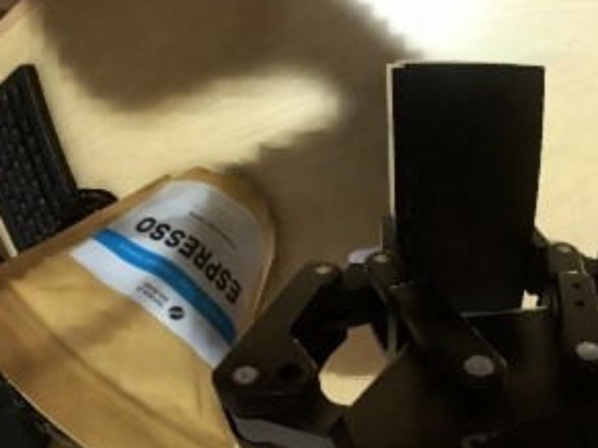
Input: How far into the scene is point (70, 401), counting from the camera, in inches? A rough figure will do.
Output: approximately 6 inches
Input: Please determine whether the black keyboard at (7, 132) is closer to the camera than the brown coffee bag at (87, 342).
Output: no
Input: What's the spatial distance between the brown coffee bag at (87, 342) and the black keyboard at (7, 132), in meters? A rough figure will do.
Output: approximately 0.28 meters
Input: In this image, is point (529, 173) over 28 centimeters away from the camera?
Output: no
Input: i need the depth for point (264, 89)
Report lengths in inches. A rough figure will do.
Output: approximately 11 inches
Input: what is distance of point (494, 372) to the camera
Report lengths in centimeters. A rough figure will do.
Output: approximately 6 centimeters
